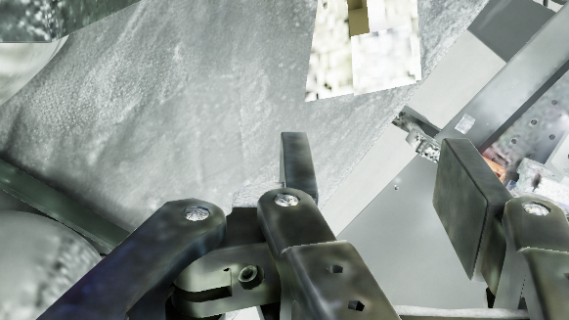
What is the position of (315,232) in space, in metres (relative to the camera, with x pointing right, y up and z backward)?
(0.006, -0.013, -0.113)

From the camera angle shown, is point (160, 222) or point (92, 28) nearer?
point (160, 222)

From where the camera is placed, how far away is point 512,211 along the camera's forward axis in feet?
0.410

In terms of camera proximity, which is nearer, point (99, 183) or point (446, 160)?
point (446, 160)

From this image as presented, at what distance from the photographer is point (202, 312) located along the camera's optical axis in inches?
4.80

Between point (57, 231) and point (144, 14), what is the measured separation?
0.599 ft

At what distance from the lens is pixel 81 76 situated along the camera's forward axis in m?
0.444

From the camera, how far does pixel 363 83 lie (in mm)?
280

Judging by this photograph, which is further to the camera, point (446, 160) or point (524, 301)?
point (446, 160)

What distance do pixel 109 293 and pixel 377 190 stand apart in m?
1.405

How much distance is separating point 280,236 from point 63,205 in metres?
0.399

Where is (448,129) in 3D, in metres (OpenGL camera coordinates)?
(0.161, 0.030, -0.604)

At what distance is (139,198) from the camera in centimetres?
48.9

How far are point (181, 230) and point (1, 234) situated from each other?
38.0 centimetres

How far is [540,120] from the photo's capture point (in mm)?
587

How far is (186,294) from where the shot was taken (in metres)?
0.123

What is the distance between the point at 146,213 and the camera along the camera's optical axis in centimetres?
49.5

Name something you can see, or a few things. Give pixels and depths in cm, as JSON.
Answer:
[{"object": "tall rectangular box", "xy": [379, 9], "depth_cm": 26.5}]
